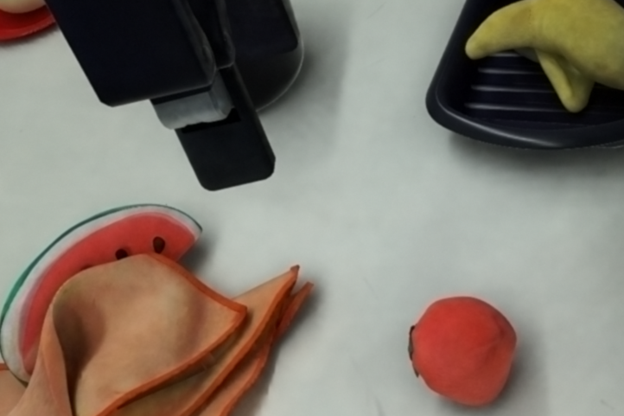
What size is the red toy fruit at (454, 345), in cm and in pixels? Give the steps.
Physical span: about 5.4 cm
Opposite edges: (409, 330), (510, 364)
Span in the image = sqrt((510 - 409)^2 + (364 - 330)^2) = 107 px
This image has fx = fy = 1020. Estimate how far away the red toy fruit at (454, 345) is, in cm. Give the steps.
Distance from the camera = focal length * physical span / span in the image = 1020 * 5.4 / 107 = 51.5 cm
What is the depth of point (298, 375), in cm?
56.0
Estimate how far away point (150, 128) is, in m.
0.732
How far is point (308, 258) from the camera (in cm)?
61.7
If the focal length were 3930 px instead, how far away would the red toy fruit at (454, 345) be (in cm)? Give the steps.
Distance from the camera = focal length * physical span / span in the image = 3930 * 5.4 / 107 = 198.3 cm
